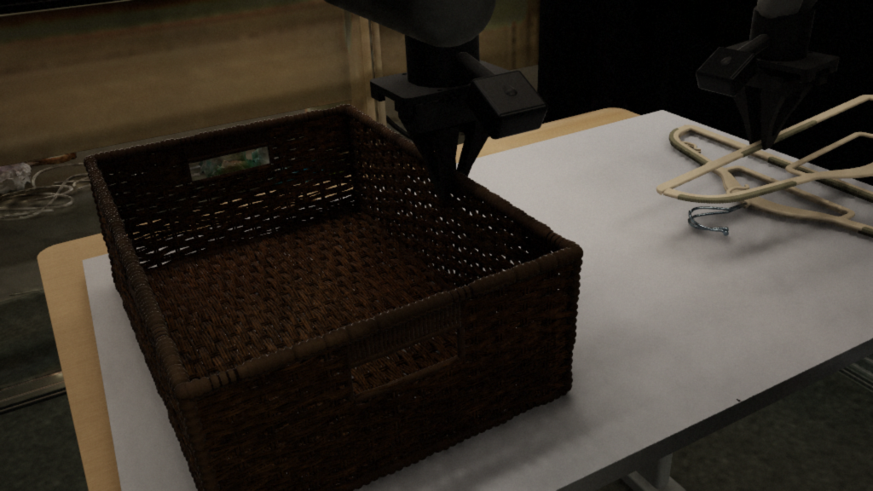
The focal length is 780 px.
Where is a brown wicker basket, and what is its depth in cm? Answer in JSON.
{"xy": [260, 415], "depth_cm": 43.8}
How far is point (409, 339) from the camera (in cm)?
47.1
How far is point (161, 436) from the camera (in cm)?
55.7
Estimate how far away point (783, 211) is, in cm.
79.8
